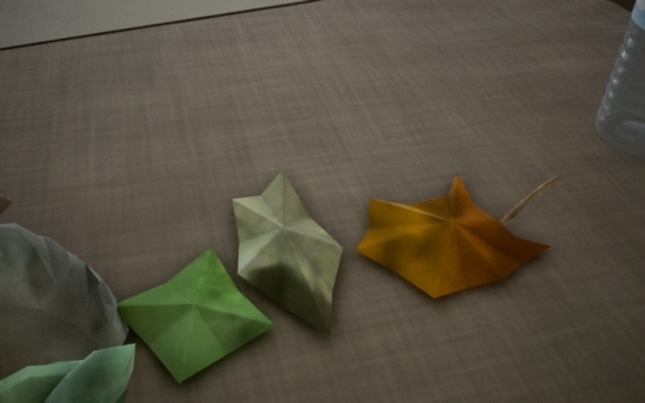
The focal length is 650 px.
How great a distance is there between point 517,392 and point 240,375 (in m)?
0.129

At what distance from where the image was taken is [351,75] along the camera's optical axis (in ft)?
1.729

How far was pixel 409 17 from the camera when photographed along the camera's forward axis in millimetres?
612

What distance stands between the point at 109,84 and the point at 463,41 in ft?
0.990

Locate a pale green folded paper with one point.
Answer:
(295, 242)

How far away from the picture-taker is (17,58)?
53.3 centimetres

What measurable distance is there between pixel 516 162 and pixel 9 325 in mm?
324

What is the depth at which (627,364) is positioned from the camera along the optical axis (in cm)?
31.7

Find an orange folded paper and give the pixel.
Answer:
(431, 258)

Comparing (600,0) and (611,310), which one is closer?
(611,310)

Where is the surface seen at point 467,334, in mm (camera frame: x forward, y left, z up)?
(329, -73, -67)

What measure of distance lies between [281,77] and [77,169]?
0.178m

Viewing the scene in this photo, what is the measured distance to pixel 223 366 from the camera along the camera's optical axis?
0.310 m

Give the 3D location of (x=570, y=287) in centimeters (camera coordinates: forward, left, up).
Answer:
(35.5, -13.5, -4.7)

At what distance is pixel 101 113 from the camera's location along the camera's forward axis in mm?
474

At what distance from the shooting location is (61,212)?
391mm

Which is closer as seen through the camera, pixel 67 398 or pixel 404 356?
pixel 67 398

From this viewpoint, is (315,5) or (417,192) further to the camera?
(315,5)

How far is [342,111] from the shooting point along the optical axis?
1.591 ft
